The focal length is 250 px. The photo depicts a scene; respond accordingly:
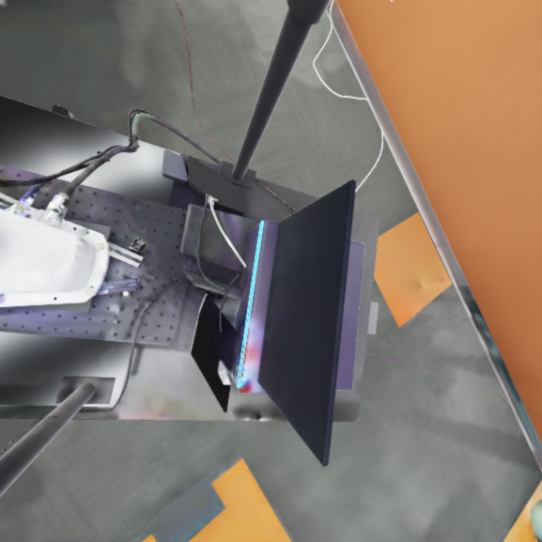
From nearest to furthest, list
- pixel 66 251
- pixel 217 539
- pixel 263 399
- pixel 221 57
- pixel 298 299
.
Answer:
pixel 298 299, pixel 66 251, pixel 263 399, pixel 217 539, pixel 221 57

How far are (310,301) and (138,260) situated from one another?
0.390m

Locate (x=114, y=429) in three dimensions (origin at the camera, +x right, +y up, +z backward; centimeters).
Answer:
(-69.8, -70.9, -117.5)

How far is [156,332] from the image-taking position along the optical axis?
55.0 centimetres

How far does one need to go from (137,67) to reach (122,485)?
201.4 centimetres

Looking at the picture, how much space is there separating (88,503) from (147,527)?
0.279 m

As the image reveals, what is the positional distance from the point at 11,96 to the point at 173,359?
145.4 cm

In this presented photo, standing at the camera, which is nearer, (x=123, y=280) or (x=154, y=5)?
(x=123, y=280)

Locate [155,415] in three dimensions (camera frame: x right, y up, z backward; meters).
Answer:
(-0.244, -0.307, -0.553)

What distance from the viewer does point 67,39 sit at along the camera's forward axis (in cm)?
118.9

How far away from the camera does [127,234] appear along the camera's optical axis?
1.782 feet

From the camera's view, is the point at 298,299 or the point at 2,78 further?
the point at 2,78

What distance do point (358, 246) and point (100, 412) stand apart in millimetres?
647

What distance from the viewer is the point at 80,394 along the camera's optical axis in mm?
468

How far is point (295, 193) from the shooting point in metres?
0.676

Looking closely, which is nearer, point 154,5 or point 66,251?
point 66,251

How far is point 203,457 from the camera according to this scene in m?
1.274

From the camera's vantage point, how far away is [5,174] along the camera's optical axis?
0.490 m

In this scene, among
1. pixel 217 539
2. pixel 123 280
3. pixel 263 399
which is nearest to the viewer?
pixel 123 280

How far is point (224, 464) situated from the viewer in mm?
1301

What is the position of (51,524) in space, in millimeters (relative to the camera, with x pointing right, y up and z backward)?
(-895, -1036, -1100)

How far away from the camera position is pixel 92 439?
1.151 metres

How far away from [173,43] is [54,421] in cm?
175.4
